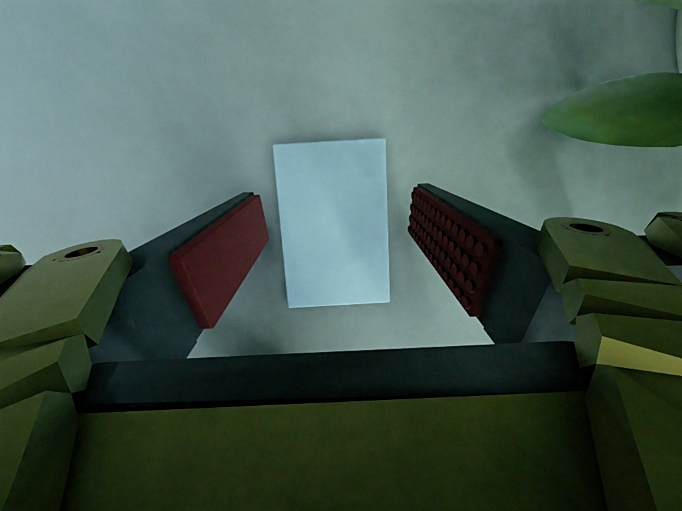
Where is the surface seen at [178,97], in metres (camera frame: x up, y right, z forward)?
(0.077, -0.079, 0.111)

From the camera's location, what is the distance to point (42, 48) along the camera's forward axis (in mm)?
107

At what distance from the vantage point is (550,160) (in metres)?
0.116

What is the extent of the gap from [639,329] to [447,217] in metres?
0.051

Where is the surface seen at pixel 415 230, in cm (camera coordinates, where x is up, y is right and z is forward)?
(1.1, 3.2, 9.6)

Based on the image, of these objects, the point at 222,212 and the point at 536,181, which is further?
the point at 536,181

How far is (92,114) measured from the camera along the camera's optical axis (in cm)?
11.1

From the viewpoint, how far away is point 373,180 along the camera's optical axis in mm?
113

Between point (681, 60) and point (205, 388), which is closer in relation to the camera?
point (205, 388)

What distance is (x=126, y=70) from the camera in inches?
4.28

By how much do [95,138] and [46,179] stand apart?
0.035m

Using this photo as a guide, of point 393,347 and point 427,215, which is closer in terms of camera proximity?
point 427,215

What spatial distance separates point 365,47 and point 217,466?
14.8cm

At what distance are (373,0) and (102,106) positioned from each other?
14.0 centimetres

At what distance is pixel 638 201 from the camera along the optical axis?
0.119 metres

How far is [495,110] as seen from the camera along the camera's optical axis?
0.112 meters

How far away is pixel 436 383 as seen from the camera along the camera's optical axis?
2.1 cm

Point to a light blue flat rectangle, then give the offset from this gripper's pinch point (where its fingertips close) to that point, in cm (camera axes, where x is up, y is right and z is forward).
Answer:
(330,225), offset (-0.5, -0.4, 1.1)
